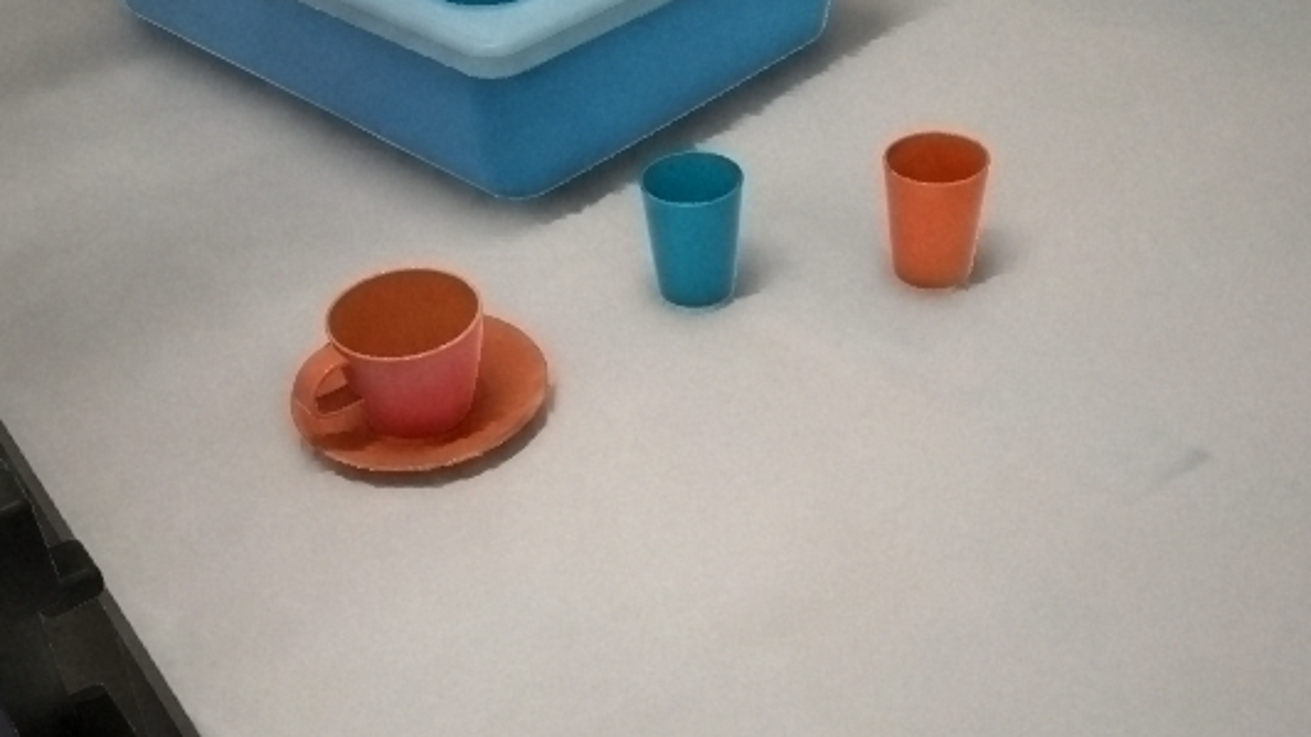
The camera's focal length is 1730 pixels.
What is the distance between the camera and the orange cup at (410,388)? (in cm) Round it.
62 centimetres

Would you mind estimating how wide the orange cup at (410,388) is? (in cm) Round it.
6 centimetres

